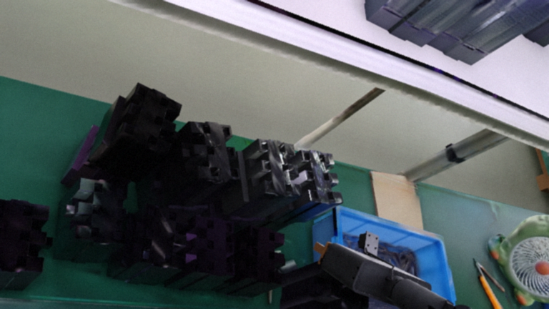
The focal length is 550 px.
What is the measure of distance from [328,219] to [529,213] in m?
1.045

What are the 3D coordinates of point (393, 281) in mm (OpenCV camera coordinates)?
(167, 178, 766)

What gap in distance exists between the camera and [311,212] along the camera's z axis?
1074 mm

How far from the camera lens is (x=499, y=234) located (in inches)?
68.17

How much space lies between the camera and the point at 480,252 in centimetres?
169.2

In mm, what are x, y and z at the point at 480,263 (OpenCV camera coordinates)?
(631, 333, 1667)

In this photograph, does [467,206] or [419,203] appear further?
[467,206]

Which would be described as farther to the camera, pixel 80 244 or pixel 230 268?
pixel 230 268

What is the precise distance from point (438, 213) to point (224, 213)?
85.5 centimetres

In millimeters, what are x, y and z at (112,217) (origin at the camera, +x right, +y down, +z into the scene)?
(-269, 105, 905)

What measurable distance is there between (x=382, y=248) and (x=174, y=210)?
646mm

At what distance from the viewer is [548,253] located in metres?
1.579

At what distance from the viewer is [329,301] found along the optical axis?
33.66 inches

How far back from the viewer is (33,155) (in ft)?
3.283

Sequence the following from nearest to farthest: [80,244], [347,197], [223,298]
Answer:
[80,244] → [223,298] → [347,197]

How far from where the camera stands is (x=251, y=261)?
3.449 feet

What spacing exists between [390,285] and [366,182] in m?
0.761

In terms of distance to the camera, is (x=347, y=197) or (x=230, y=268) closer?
(x=230, y=268)

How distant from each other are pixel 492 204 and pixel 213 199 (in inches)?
47.34

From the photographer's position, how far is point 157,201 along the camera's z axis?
3.322 feet

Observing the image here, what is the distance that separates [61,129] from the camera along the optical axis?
1054 millimetres

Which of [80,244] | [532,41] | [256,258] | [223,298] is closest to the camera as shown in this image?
[532,41]

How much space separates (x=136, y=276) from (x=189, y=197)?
16.9 centimetres
